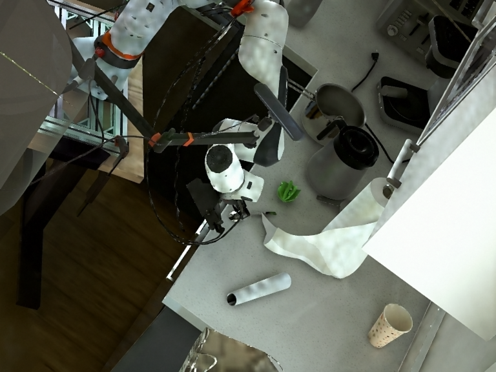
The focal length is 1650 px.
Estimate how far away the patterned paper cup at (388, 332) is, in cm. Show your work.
Real size ≈ 12.6 cm
Edge pixels: (379, 347), (404, 308)
Size in the image = √((404 - 379)² + (347 - 308)²) = 46 px
Distance from the camera = focal length × real size / size in the image = 1650 × 12.6 / 46 = 452.0 cm
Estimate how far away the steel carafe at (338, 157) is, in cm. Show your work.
Real size ≈ 21.6 cm
Edge pixels: (315, 189), (361, 128)
Size in the image = √((361 - 315)² + (189 - 128)²) = 76 px
Distance from the camera = focal length × real size / size in the image = 1650 × 21.6 / 76 = 468.9 cm
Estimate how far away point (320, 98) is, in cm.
487.2
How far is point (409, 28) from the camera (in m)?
5.21
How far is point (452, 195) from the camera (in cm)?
369.2
